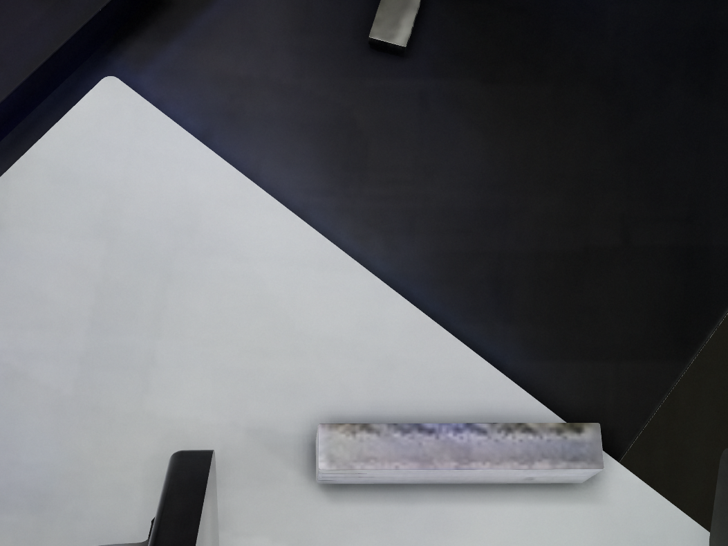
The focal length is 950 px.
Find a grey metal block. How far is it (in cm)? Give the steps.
Position in the image: (536, 463)
Opposite edges: (315, 453), (602, 453)
Size in the image = 602 - 315 = 287 px
True size ≈ 5.9 cm
Depth = focal length * true size / size in the image = 950 * 5.9 / 287 = 19.5 cm
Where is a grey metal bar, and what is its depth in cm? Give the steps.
Position in the image: (389, 30)
Opposite edges: (375, 16), (412, 27)
Size in the image = sqrt((412 - 375)^2 + (27 - 16)^2) = 39 px
True size ≈ 1.0 cm
Depth = focal length * true size / size in the image = 950 * 1.0 / 39 = 24.4 cm
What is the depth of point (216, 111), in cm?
24.5
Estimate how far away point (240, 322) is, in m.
0.221
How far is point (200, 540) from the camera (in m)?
0.131
